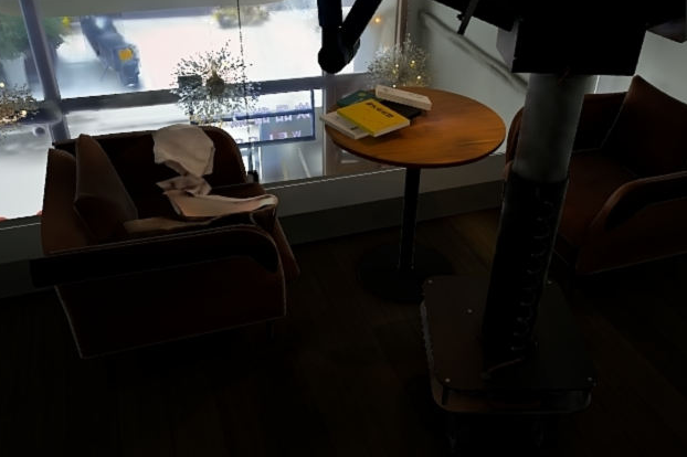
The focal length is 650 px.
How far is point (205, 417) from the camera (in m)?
2.20
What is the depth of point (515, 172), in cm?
170.1
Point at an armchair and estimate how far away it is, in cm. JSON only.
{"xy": [212, 297], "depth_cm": 214.5}
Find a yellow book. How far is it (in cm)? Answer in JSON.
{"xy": [380, 119], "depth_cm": 238.3}
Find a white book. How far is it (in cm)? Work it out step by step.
Position in the image: (407, 96)
Edge pixels: (375, 90), (431, 104)
Size in the image = sqrt((431 - 375)^2 + (104 - 90)^2) = 58 px
Physical size ≈ 22.5 cm
Depth = focal length * physical size / size in the image = 650 * 22.5 / 58 = 252.2 cm
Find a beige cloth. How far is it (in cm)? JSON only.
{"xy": [182, 147], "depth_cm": 244.3}
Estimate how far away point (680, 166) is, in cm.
274.2
